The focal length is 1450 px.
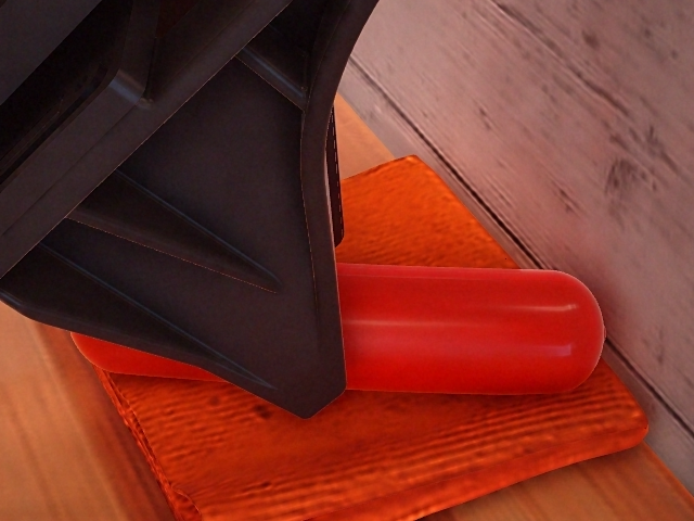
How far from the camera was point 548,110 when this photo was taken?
31.3cm

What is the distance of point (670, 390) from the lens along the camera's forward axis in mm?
296

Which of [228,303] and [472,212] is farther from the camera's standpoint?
[472,212]

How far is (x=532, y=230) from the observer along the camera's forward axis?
0.332 m

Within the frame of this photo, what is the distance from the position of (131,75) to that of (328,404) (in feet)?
0.311

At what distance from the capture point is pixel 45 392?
315 millimetres

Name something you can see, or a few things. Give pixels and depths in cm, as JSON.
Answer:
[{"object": "red cylinder", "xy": [545, 343], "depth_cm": 29.5}]

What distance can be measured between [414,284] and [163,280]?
2.29 inches

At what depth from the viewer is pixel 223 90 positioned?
0.778 feet

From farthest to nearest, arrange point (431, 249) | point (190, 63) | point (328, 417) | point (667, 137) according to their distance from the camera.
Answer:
point (431, 249) > point (328, 417) > point (667, 137) > point (190, 63)

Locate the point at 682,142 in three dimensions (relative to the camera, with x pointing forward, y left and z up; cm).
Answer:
(27.2, -6.3, 2.2)

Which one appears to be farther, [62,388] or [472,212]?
[472,212]

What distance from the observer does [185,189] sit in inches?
9.84

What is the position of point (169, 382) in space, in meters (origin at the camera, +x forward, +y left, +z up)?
(0.304, 0.037, -0.025)

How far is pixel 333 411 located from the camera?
0.302 m

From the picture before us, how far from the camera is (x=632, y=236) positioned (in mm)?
295

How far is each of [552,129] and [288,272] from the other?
0.080 m

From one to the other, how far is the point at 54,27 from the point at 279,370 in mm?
87
